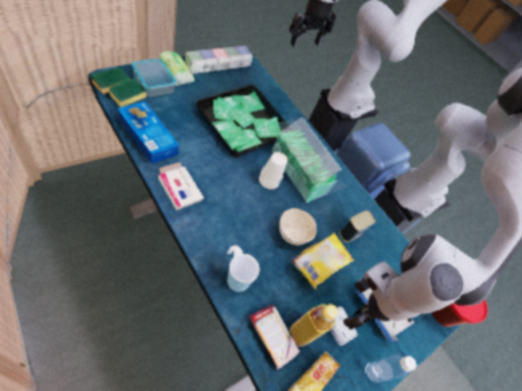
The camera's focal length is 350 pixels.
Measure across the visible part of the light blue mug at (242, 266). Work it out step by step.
Actual span ≈ 9.5 cm
Endpoints: (242, 253), (242, 290)
Span in the image = 290 - 253 = 37 px
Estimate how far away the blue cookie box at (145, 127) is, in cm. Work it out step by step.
Actual span ≈ 22.3 cm
Endpoints: (128, 105), (168, 158)
Span in the image = √((168 - 128)² + (158 - 105)²) = 66 px
Depth = focal length · actual span / span in the image = 350 · 22.3 / 66 = 118.3 cm
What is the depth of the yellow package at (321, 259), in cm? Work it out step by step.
Actual span ≈ 10.0 cm
Endpoints: (311, 245), (332, 273)
Span in the image = √((332 - 311)² + (273 - 245)²) = 35 px
Depth = focal length · actual span / span in the image = 350 · 10.0 / 35 = 100.0 cm
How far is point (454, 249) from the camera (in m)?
0.740
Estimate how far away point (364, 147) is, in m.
1.397
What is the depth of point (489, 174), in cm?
69.0
